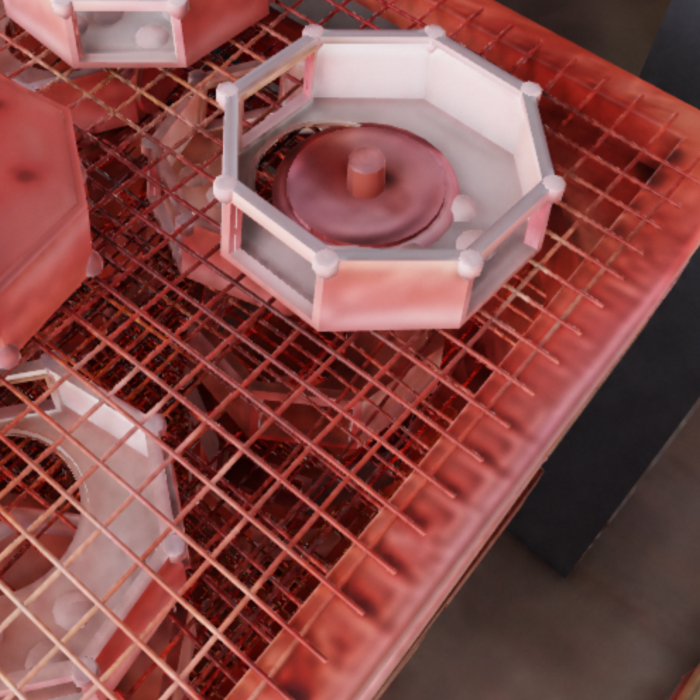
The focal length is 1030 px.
the point at x=480, y=170–the red mesh tray at pixel x=680, y=158 distance: 9 cm
line length the point at x=625, y=620 to the point at x=688, y=452: 23 cm
depth reading for the red mesh tray at pixel x=680, y=158: 42 cm
estimated 3D distance, the point at x=343, y=326 to the point at x=607, y=13: 150 cm
the point at x=480, y=170 depth (from camera): 39 cm
the point at x=456, y=445 depth: 34 cm
proximity winner the point at x=607, y=13 vs the point at x=343, y=326: the point at x=343, y=326
sensor-to-point at x=625, y=620 distance: 115 cm
